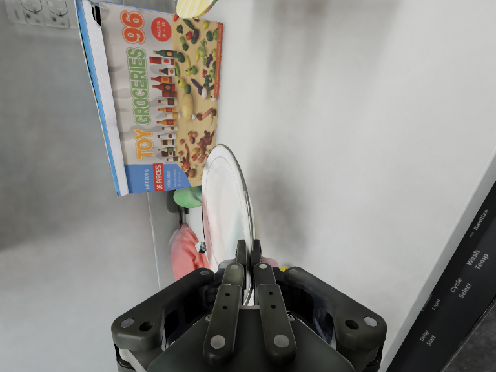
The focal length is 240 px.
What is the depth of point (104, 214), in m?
0.666
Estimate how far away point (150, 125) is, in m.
0.382
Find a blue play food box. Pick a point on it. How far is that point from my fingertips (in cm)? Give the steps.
Where the fingertips would meet: pixel (248, 250), depth ≈ 20.0 cm
Blue play food box: pixel (168, 106), depth ≈ 37.9 cm
Forward = object depth - fingertip depth = 37.9 - 20.0 = 17.9 cm
Right of the fingertips ≈ -12.5 cm
Down from the fingertips ≈ -17.8 cm
Total distance = √(forward² + right² + down²) = √(17.9² + (-12.5)² + (-17.8)²) = 28.2 cm
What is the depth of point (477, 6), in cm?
12.3
